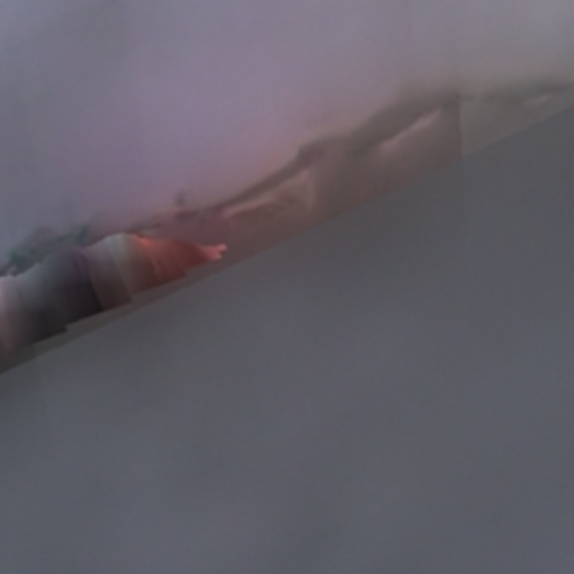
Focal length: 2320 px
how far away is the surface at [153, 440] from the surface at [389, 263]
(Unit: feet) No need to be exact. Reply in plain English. Measured in 3D, the distance from the surface at [389, 263] to the surface at [153, 440] is 1 ft.
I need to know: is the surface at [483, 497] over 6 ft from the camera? Yes.
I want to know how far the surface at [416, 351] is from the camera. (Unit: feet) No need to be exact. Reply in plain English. The z-distance from the camera to the surface at [416, 351] is 8 ft.
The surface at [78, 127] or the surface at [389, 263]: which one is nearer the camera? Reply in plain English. In this photo, of the surface at [78, 127] and the surface at [389, 263], the one closer to the camera is the surface at [78, 127].
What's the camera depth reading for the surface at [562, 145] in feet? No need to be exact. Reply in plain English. The surface at [562, 145] has a depth from the camera of 8 ft.
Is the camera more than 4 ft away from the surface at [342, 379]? Yes.
